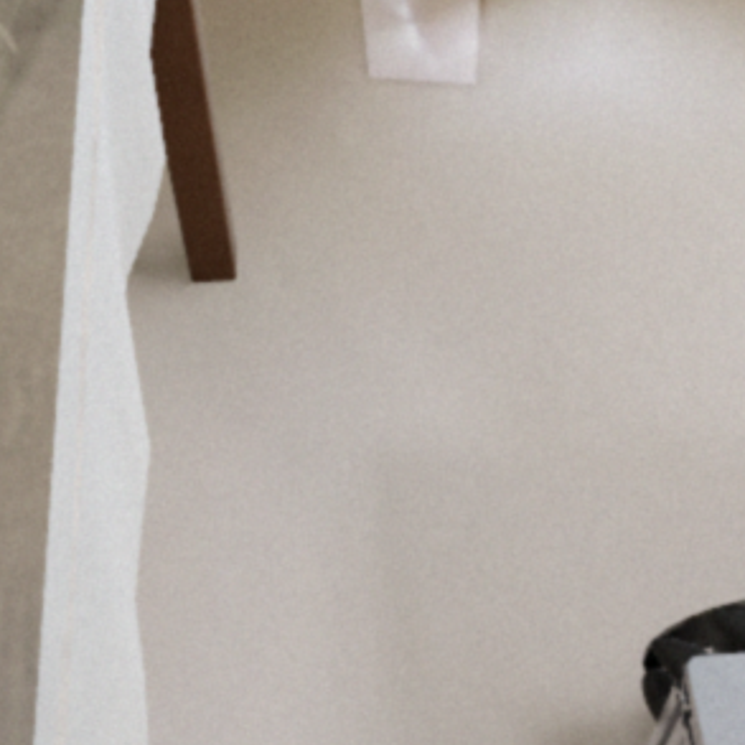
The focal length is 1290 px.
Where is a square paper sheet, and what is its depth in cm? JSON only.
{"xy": [428, 26], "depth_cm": 150.6}
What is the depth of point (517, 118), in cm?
141.4
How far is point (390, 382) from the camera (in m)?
1.20
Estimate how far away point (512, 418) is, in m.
1.18
